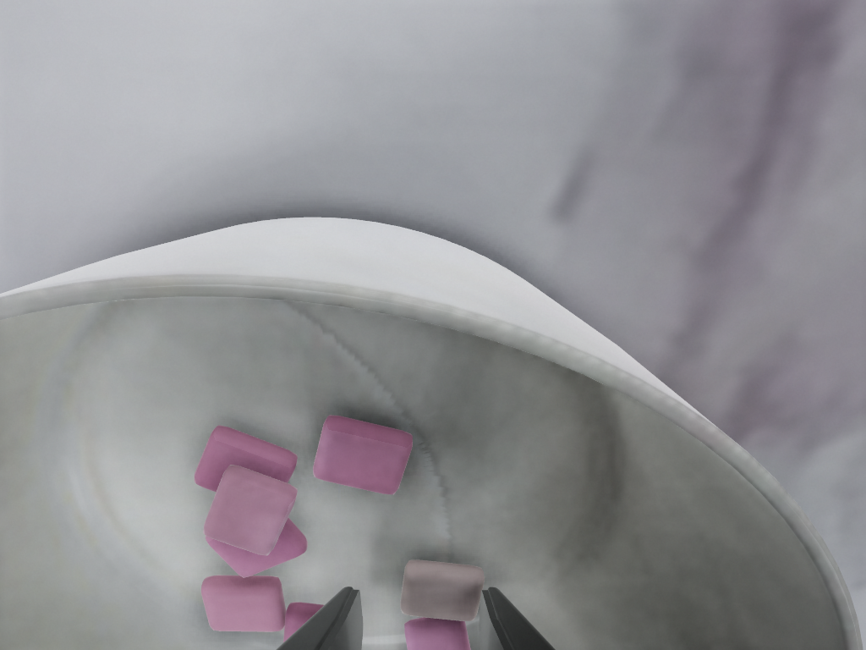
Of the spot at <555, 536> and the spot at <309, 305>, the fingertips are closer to the spot at <555, 536>.
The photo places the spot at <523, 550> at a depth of 126mm.
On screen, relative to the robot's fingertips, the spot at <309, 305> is higher.
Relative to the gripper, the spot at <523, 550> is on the right.
